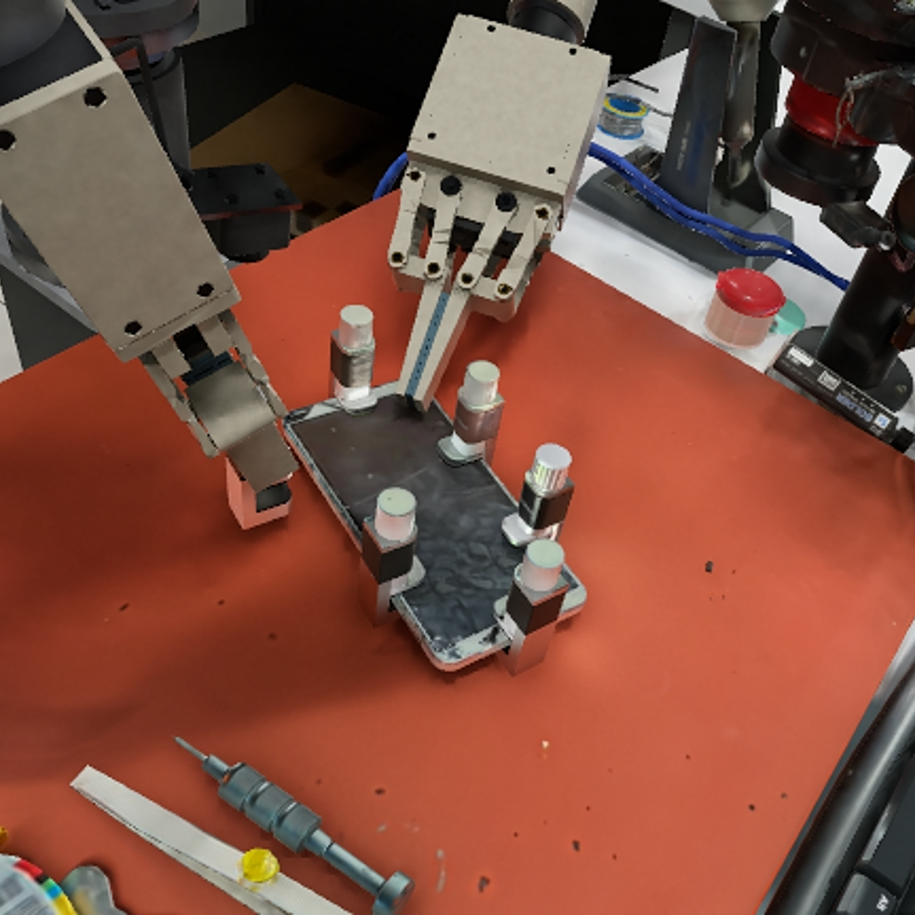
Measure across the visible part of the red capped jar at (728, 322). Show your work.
True size ≈ 3.9 cm
Opposite edges: (705, 313), (764, 336)
Size in pixels = sqrt((764 - 705)^2 + (336 - 313)^2) = 63 px
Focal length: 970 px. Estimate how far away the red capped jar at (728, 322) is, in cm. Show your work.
Depth = focal length * true size / size in pixels = 970 * 3.9 / 63 = 60.0 cm
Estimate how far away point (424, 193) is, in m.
0.476
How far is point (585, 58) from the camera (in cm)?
48.4
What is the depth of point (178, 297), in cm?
28.1
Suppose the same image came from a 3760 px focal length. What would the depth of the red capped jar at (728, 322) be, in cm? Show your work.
Depth = focal length * true size / size in pixels = 3760 * 3.9 / 63 = 232.8 cm
